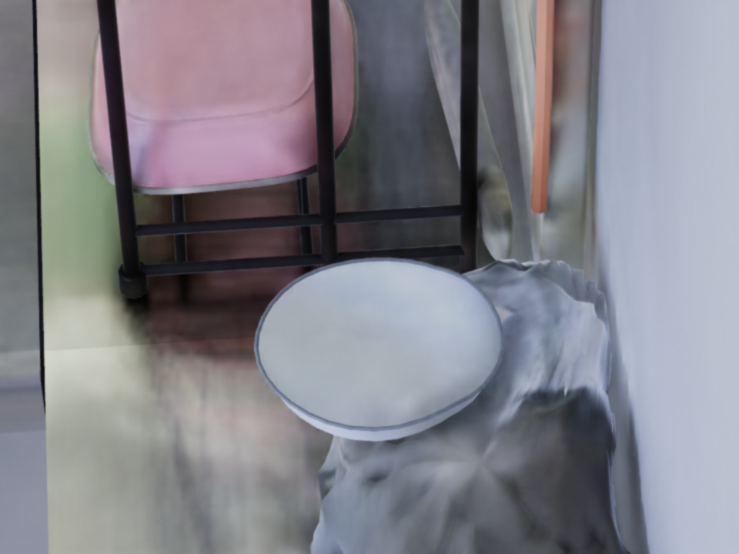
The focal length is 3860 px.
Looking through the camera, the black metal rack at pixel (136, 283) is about 1.96 metres away.
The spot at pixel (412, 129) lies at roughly 2.04 metres from the camera.
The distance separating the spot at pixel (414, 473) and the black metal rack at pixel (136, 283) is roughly 0.24 metres.
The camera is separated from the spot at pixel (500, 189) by 1.92 metres.
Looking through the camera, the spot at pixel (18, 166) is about 2.03 metres away.
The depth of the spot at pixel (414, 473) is 1.77 metres.
